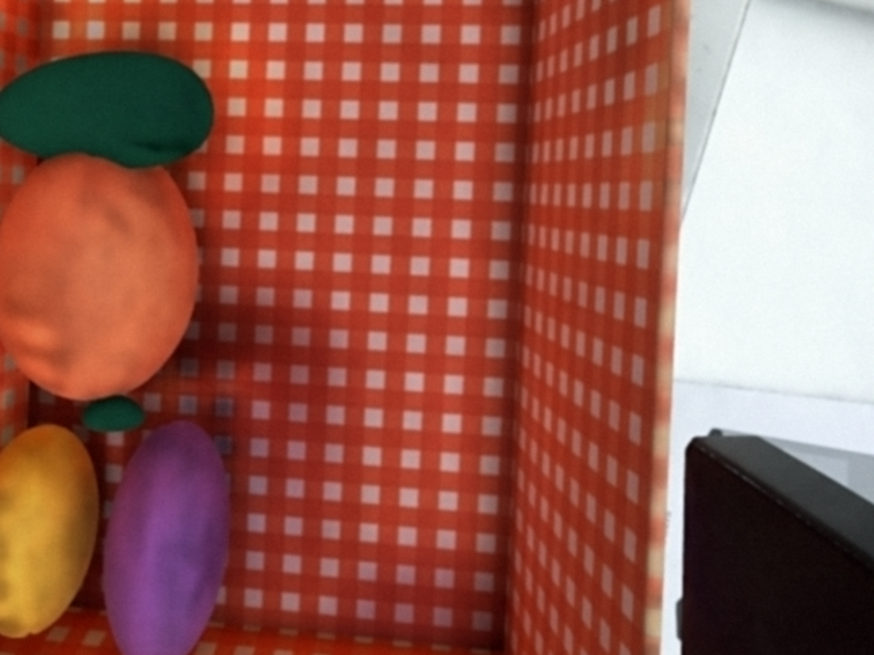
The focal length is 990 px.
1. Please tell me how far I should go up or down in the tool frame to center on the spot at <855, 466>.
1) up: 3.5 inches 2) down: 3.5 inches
2
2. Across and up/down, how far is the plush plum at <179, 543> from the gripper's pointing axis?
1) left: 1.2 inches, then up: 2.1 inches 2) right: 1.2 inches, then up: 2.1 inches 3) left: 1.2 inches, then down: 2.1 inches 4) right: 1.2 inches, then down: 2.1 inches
3
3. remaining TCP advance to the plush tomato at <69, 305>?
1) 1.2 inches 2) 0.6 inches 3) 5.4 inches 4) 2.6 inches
3
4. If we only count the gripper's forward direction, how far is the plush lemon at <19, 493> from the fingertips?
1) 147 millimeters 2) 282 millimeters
1
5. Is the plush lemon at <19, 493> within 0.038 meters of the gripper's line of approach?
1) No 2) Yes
1
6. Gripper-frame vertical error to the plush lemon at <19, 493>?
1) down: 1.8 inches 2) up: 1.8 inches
1
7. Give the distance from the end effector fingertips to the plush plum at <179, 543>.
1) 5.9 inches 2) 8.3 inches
1
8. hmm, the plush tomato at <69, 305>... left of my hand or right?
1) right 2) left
2
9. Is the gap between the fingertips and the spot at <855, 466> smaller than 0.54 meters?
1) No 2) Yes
2
